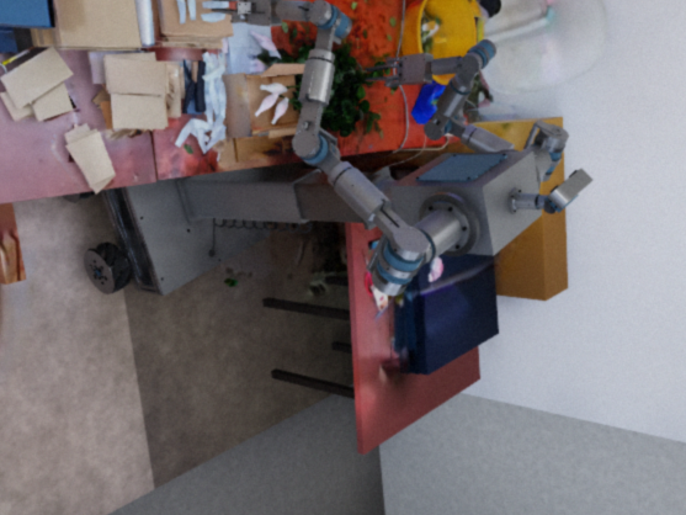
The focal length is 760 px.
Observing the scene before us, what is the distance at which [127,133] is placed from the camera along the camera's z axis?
6.391 feet

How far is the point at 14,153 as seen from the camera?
5.672 ft

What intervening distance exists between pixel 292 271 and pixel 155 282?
40.48 inches

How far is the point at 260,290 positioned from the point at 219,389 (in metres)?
0.482

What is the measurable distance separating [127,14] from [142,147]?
0.338 m

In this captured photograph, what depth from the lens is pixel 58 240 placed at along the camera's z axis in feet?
8.860

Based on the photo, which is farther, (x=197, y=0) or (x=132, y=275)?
(x=132, y=275)

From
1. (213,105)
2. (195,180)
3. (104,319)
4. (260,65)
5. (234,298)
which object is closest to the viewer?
(213,105)

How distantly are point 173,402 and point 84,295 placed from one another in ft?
2.056

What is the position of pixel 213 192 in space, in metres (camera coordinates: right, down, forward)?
(-0.441, -0.221, 2.578)

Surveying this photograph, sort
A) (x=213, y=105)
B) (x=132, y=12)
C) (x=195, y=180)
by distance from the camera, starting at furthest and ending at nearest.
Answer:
(x=195, y=180)
(x=213, y=105)
(x=132, y=12)

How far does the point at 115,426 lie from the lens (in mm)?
2935

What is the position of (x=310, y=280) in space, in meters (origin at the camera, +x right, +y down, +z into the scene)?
(-0.157, 0.112, 3.714)

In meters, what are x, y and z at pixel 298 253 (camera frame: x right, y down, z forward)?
(-0.213, -0.021, 3.635)

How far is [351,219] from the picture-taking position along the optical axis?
2.228 metres

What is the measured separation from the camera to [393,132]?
9.156 ft

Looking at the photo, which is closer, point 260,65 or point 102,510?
point 260,65

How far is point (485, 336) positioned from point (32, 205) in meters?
1.840

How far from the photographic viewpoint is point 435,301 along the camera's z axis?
287.3cm

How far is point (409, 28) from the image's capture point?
2711 mm

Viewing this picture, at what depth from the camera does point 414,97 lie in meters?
2.873

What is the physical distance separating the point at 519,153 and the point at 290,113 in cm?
69.5

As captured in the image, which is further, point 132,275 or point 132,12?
point 132,275
